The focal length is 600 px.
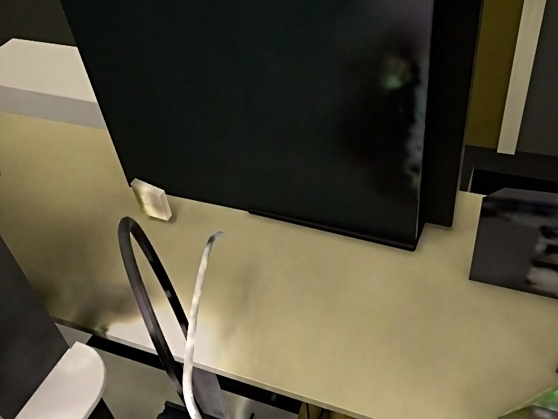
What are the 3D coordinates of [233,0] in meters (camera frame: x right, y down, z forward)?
(-0.043, -0.200, 0.571)

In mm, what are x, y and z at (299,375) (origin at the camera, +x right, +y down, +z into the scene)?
(21, 166, 598)

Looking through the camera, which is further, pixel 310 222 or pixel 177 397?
pixel 177 397

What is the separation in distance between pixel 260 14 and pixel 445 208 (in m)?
0.301

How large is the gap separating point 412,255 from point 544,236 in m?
0.158

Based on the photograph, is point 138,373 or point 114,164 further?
point 138,373

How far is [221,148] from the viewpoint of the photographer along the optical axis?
0.716 metres

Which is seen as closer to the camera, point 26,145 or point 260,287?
point 260,287

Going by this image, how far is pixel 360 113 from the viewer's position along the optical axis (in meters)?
0.603

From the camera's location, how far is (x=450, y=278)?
2.184ft

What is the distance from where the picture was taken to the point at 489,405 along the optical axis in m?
0.554

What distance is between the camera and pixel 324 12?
0.543 m

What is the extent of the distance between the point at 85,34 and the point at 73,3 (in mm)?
37

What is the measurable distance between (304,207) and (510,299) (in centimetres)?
25.5

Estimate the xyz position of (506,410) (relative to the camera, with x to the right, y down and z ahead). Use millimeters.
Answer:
(210, 185, 548)

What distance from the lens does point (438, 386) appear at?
57.3cm

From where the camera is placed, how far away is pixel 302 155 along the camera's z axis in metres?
0.673

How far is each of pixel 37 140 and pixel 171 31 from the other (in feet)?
1.433

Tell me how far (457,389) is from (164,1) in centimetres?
47.8

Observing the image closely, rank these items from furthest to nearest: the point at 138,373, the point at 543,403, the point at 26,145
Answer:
the point at 138,373 → the point at 26,145 → the point at 543,403

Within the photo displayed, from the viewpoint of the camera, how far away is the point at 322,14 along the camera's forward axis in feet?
1.789

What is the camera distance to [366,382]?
0.584 m

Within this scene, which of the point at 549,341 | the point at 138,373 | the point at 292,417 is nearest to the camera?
the point at 549,341
